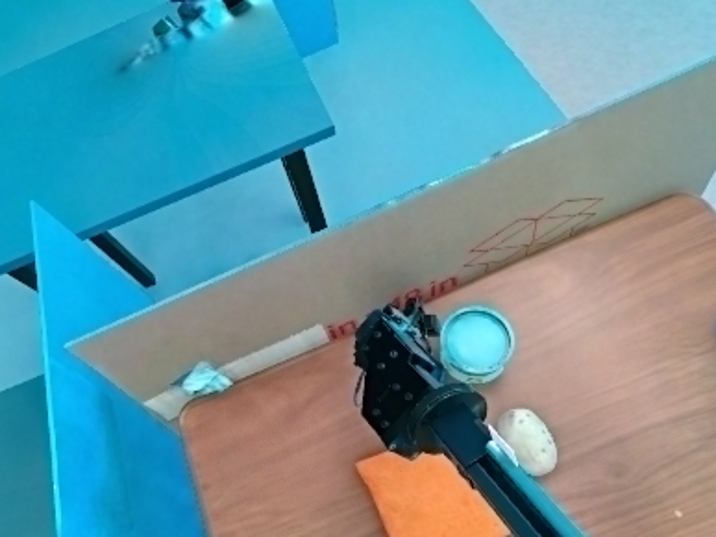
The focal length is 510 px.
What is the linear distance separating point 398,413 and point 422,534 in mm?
217

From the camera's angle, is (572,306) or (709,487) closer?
(709,487)

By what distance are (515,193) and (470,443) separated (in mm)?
288

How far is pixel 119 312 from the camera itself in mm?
762

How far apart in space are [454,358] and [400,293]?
0.10m

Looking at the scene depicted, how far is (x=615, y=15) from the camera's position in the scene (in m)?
1.67

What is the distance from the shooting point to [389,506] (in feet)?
1.55

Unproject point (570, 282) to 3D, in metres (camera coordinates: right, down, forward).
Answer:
(0.216, 0.017, 0.567)

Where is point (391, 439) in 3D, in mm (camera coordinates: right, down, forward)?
(18, 104, 306)

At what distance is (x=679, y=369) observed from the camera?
1.701 feet

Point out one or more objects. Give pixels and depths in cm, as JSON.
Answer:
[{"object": "long thin upright panel", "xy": [489, 206], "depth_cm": 50.0}]

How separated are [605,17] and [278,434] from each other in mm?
1679

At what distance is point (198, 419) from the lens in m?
0.54

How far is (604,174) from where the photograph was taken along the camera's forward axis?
534mm

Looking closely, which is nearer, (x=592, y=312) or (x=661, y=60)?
(x=592, y=312)

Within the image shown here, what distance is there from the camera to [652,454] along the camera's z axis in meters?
0.49

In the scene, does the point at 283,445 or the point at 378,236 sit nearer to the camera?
the point at 378,236

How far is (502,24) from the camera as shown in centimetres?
171.3
